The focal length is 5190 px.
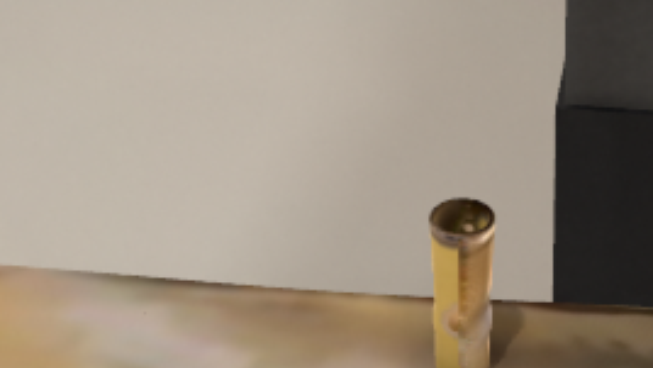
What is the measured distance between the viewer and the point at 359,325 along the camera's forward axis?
3.528 ft

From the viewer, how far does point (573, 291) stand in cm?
154.9

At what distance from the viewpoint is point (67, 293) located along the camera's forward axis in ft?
3.563

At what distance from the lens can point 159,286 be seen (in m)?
1.087

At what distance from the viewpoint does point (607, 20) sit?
1492 millimetres

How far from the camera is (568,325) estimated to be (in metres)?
1.074

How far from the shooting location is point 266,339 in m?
1.072
